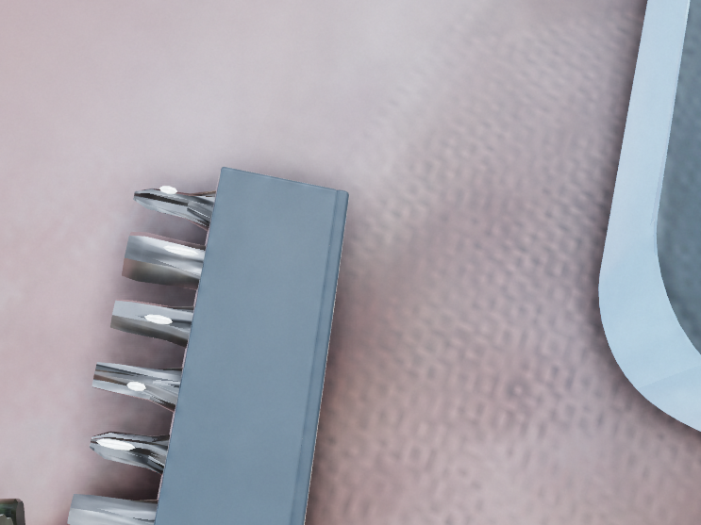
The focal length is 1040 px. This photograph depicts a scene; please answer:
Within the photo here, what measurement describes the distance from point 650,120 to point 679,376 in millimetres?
35

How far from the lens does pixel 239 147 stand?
0.472 feet

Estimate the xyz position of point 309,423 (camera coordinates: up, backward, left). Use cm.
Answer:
(-1.9, -12.3, 0.5)

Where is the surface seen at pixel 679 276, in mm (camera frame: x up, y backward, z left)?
(-2, -122, -38)

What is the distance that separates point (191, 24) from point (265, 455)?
6.4cm

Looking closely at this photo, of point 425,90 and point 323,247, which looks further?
point 425,90

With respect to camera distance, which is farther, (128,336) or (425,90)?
(425,90)

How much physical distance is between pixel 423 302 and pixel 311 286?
0.020 m

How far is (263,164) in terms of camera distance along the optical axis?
0.472 feet

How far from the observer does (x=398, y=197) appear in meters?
0.147

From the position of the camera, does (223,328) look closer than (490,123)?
Yes

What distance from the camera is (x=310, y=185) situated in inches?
5.25

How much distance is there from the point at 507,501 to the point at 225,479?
0.039 metres

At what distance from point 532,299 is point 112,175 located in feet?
0.197

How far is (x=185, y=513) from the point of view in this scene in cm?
11.7

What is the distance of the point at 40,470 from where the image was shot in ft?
0.408

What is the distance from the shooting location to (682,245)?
124mm

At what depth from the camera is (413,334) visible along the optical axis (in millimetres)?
141

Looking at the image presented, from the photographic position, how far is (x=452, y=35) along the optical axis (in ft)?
0.517

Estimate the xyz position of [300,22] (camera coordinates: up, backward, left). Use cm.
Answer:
(3.5, -15.3, 0.7)

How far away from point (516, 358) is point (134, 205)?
0.056 metres
